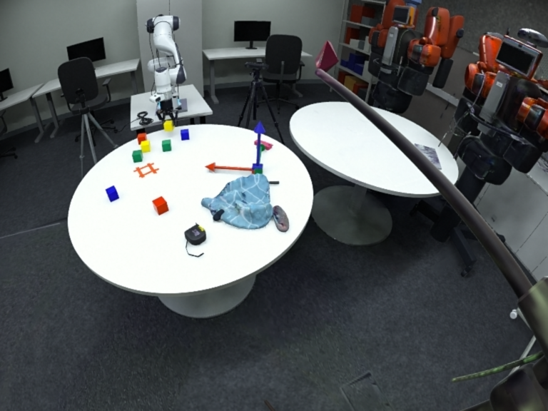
How far are the surface at <128, 165> and the light blue cloth @ <253, 190> from each other (inches)? A rough figure will do. Number only.

28

From where this photo was taken, how far away is the light blue cloth @ <253, 190> (inches)? A rough figure will do. Number only.

45

How much farther into the scene does the surface at <128, 165> lie than the surface at <75, 208> (inches)? A rough figure will do. Number only.

10

Which is nearer to us in this shot, the surface at <491, 105> or the surface at <258, 257>?

surface at <258, 257>

Tell me how far it is between the surface at <491, 105> and the surface at <190, 208>. (Unit: inches) A rough figure will do. Number only.

71

What depth does the camera see the surface at <157, 235> at (inches)? A rough figure will do. Number only.

38

What's the z-distance of the surface at <145, 161> from the camera (inches)? A rough figure will do. Number only.

52

